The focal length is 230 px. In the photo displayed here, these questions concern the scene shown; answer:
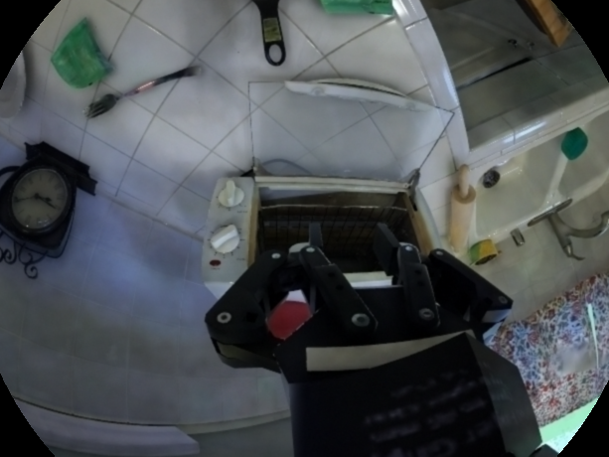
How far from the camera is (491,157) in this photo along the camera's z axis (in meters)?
0.36

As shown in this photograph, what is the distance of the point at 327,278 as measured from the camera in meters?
0.09

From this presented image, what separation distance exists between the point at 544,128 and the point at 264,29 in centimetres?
56.2

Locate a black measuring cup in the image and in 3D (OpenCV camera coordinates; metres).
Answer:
(270, 12), at (-0.032, -0.205, 0.151)

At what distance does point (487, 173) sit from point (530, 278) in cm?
44.8

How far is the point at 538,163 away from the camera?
0.50 m

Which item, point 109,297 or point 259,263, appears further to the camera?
point 109,297

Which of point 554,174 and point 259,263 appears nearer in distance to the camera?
point 259,263

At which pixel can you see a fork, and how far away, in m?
(187, 72), 0.218 m

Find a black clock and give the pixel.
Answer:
[48,197]

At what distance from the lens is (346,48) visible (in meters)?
0.22

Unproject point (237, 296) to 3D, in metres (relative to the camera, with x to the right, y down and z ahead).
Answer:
(-0.027, 0.027, 0.088)

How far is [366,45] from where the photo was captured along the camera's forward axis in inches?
8.33

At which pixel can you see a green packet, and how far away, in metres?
(101, 69), 0.168 metres

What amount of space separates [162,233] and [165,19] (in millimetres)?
444

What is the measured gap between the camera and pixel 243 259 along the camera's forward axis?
291 millimetres

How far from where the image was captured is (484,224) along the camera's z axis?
69.6 centimetres

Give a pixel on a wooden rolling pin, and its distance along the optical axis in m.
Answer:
(461, 217), 0.452 m

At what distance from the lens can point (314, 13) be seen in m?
0.18

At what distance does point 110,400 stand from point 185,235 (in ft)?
1.38

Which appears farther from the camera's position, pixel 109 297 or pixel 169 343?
pixel 169 343

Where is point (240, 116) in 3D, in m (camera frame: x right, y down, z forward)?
(-0.090, -0.157, 0.293)
